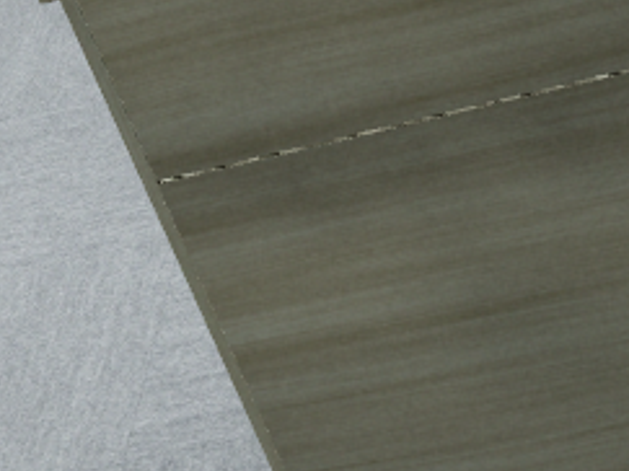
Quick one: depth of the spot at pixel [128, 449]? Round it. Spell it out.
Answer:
two hundred fifty-nine centimetres
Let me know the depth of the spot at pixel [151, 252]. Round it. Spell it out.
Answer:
two hundred ninety-seven centimetres
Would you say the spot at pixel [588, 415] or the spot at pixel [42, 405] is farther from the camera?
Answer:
the spot at pixel [42, 405]
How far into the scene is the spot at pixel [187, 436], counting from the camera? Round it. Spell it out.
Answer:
two hundred fifty-seven centimetres
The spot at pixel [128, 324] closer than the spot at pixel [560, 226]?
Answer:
no
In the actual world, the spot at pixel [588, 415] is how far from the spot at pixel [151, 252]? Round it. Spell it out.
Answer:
one hundred seventy-nine centimetres
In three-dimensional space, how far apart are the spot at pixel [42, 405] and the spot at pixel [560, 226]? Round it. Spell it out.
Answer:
one hundred sixty-nine centimetres
